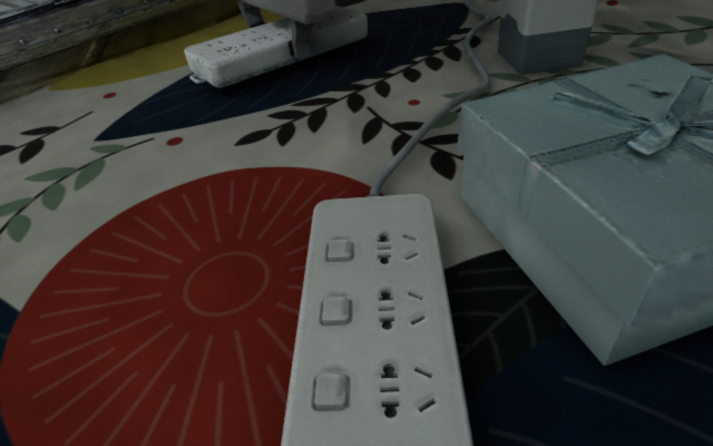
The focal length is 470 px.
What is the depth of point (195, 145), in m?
0.422
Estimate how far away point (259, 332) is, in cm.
25.6
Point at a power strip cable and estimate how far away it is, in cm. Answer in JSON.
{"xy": [421, 131], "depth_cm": 36.8}
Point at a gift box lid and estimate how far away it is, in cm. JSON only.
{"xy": [627, 136], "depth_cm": 23.7}
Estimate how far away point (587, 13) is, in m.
0.434
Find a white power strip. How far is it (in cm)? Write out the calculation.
Pixel: (262, 46)
Edge pixels: (191, 70), (288, 42)
Size in pixels = sqrt((288 - 191)**2 + (70 - 42)**2) = 101 px
Physical size ~ 10.8 cm
Distance = focal length * physical size / size in pixels = 470 * 10.8 / 101 = 50.3 cm
